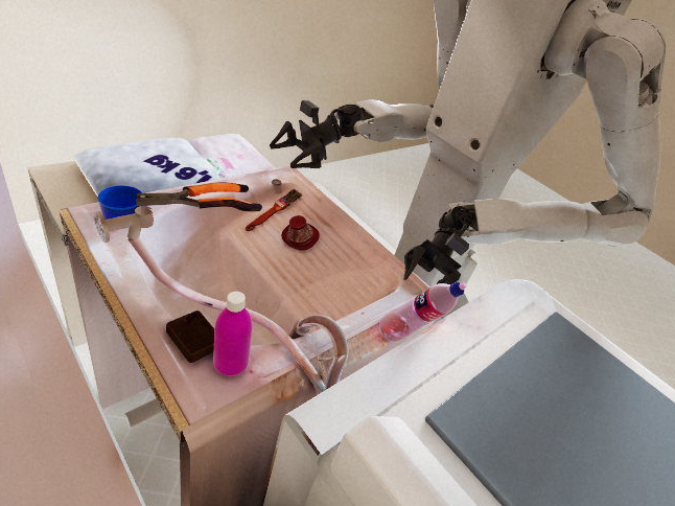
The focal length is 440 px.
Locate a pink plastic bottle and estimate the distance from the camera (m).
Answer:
(397, 326), 0.934 m

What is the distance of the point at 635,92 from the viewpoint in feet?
2.730

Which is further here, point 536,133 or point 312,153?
point 536,133

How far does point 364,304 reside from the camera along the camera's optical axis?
3.672 ft

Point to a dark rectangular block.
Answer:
(192, 327)

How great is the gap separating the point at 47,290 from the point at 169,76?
1.125m

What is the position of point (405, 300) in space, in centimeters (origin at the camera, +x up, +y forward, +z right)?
(-11.6, 107.7, 17.0)

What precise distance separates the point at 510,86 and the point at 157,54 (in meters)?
1.778

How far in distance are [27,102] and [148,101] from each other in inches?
19.21

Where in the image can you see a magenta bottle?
(238, 332)

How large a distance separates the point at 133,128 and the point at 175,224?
1.315 metres

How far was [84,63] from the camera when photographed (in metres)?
1.930

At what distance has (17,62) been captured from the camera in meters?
1.791

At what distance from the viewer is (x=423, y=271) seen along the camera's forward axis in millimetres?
1348

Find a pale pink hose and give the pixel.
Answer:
(168, 280)

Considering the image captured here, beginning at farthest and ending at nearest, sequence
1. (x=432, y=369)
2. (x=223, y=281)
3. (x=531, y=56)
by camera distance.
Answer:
(x=223, y=281) > (x=531, y=56) > (x=432, y=369)

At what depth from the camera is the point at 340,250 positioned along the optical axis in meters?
1.227

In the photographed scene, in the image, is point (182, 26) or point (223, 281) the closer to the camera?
point (223, 281)

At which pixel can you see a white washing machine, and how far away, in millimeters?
[336,454], 560 millimeters

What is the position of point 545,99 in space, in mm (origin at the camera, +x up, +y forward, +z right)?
(374, 1038, 510)

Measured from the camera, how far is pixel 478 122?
996 mm

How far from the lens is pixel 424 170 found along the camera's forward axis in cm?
123.4
